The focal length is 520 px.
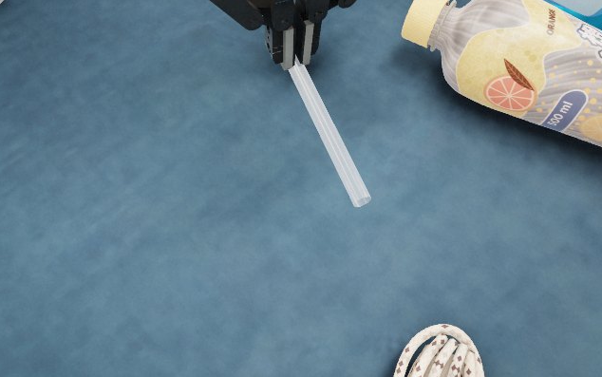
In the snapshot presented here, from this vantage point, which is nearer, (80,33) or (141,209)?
(141,209)

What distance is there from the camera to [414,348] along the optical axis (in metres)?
0.239

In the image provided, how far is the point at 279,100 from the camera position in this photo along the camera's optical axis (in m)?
0.332

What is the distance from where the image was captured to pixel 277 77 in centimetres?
34.2

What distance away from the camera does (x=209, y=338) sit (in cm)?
25.9

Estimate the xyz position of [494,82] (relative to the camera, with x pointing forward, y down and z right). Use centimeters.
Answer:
(29.4, -6.0, 11.0)

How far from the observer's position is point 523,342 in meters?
0.263

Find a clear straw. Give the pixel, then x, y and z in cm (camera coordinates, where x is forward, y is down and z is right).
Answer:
(345, 169), at (29.5, -1.1, 2.5)

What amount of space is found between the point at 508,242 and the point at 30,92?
1.001ft

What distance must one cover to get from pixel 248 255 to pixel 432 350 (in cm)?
10.6

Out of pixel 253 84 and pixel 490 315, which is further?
pixel 253 84

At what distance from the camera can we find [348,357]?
10.10 inches

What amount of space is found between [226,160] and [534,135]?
7.60 inches

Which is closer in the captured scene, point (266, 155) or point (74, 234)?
point (74, 234)

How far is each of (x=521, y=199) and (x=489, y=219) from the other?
2.5 cm

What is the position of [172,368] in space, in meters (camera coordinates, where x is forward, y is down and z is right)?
(0.251, 0.088, -0.063)

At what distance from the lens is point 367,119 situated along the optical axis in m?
0.328

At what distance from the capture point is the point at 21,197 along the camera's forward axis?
0.293 meters
